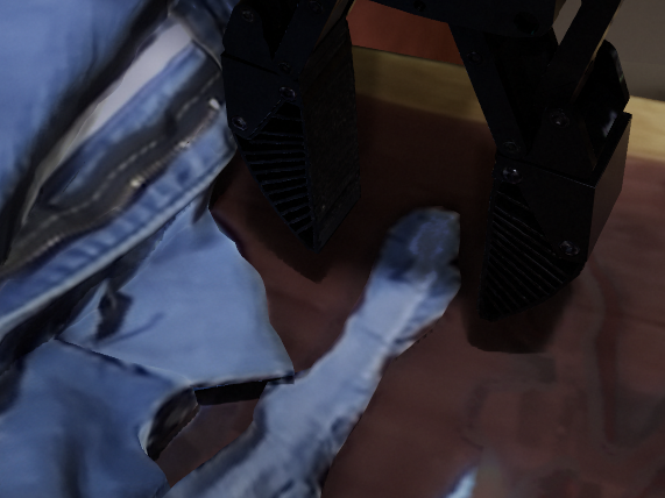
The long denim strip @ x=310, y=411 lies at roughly 320 mm from the camera.
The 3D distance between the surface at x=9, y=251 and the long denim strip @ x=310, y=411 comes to 100 mm.
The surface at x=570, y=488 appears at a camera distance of 309 mm.
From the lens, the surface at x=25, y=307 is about 305 mm away.
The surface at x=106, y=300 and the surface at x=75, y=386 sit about 36 mm from each other.
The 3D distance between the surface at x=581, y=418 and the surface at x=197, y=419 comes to 111 mm.
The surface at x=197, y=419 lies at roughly 327 mm from the camera.
